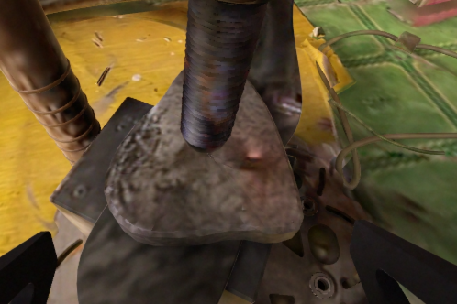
How should the jaws travel relative to themselves to get to the brown power cord near [405, 43]? I need it in centimetres. Round it. Just the number. Positive means right and up and forward. 29, 0, 33
Work out how far the gripper fingertips are from the spot at pixel [236, 199]. I need it in centimetres. Round it. Just the number. 4
Give the two-axis move, ignoring depth, that centers the gripper on the spot at pixel [214, 283]. I need it in centimetres. Round it. Just the number. Count right and up as positive. 1, -4
Is the spot at pixel [213, 141] inside 8 centimetres of the manipulator's finger tips? Return a boolean. true
Give the along-axis distance from the fingertip plane to the spot at pixel [214, 283]. I need it in centimetres. Round it. Just the number. 2
